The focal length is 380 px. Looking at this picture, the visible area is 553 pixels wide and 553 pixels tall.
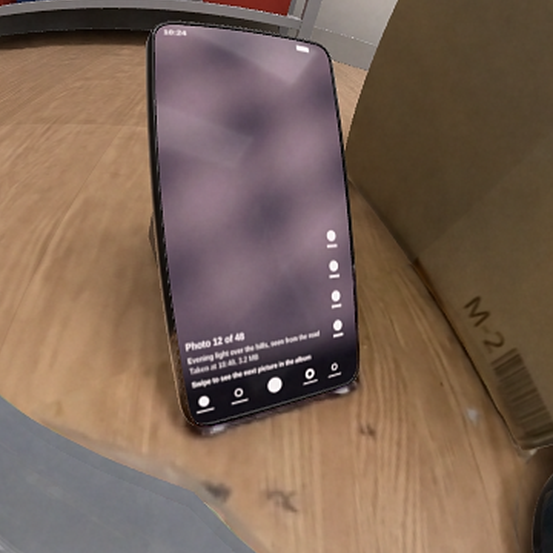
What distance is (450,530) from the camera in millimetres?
126

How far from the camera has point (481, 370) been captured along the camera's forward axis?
0.656 ft

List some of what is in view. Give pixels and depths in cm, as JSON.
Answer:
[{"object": "black phone", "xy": [248, 243], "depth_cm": 14.2}]

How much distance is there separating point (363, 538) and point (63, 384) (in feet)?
0.456

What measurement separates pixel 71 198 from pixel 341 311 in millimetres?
199

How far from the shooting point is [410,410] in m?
0.171

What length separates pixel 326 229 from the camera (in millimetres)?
159

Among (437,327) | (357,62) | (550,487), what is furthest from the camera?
(357,62)

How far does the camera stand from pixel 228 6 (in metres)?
0.671

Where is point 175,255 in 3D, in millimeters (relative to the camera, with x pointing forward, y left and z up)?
(130, 35, 8)

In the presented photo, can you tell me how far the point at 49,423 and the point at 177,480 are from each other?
57 mm

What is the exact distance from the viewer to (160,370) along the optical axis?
0.512ft

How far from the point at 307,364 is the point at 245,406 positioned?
1.27 inches

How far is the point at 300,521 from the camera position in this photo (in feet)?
0.394

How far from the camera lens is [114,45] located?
715 mm

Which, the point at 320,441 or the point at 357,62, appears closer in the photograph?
the point at 320,441

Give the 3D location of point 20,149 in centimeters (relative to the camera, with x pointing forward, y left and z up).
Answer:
(27.7, 23.0, 12.2)

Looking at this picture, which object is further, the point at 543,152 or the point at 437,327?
the point at 437,327
